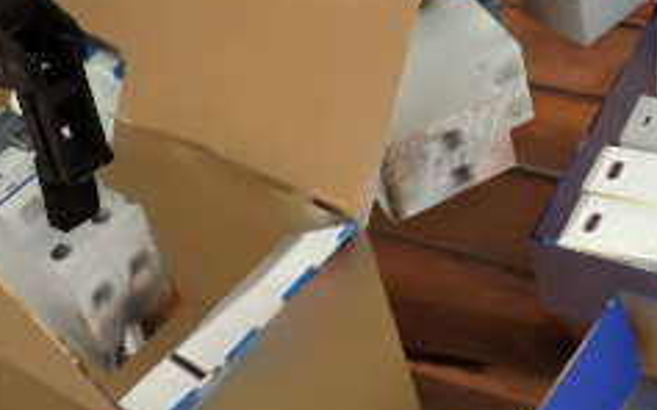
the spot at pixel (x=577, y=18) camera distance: 643 mm.
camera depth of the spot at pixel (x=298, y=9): 490 mm.
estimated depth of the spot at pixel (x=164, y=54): 524 mm.
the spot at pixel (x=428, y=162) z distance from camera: 591 mm.
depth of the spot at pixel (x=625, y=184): 531 mm.
